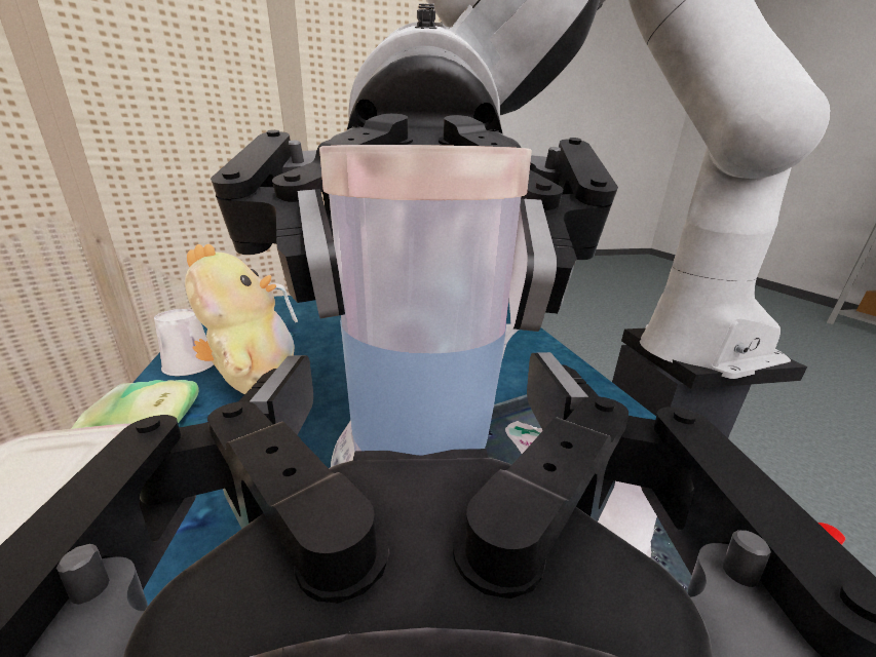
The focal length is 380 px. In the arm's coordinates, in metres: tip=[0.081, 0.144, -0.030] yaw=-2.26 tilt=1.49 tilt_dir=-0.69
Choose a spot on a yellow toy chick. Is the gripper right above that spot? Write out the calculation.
Yellow toy chick: at (234, 348)
Going straight down, the gripper lands at: (420, 379)
Gap right in the image ≈ -0.222 m
Gap up in the image ≈ 0.282 m
Image right, in the arm's axes = (cos(yaw), sin(yaw)) = (cos(-2.26), sin(-2.26)) = (-0.636, -0.772)
Image up, in the arm's axes = (-sin(yaw), cos(yaw)) = (0.772, -0.636)
Move = gap right * image right + gap up * image up = -0.222 * (-0.636, -0.772) + 0.282 * (0.772, -0.636) = (0.359, -0.008) m
Target = tip + move = (0.081, 0.144) + (0.359, -0.008) = (0.440, 0.136) m
Distance to move = sqrt(0.359^2 + (-0.008)^2) = 0.359 m
Lined up (within 0.02 m)? 0.359 >= 0.02, so no
